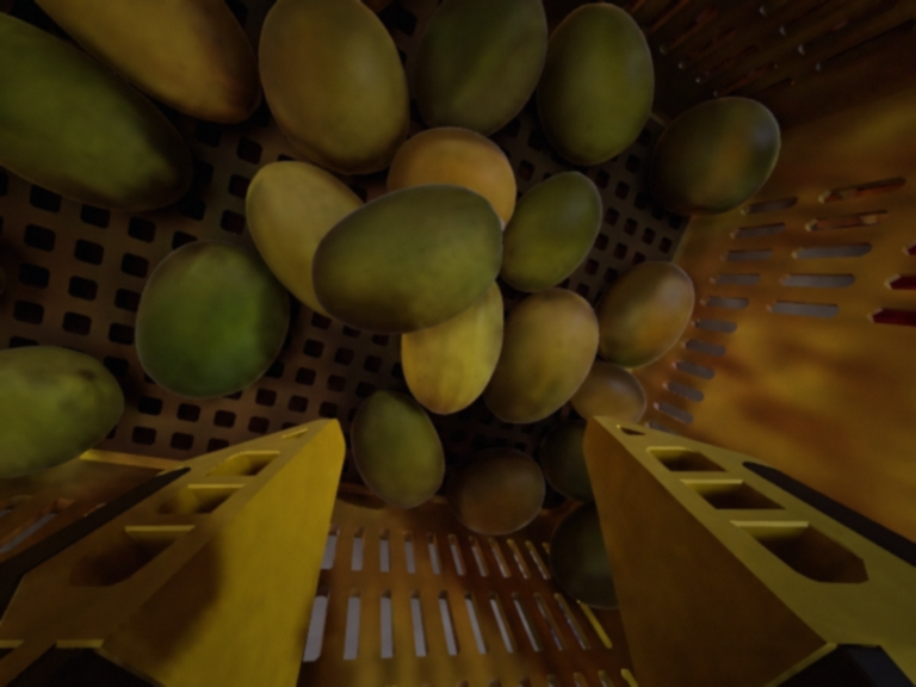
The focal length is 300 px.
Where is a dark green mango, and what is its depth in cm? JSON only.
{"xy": [387, 260], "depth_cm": 10.4}
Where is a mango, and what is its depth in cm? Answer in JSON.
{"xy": [214, 326], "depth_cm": 13.1}
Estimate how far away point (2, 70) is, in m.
0.10
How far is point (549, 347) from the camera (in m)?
0.17
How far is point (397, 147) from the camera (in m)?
0.15
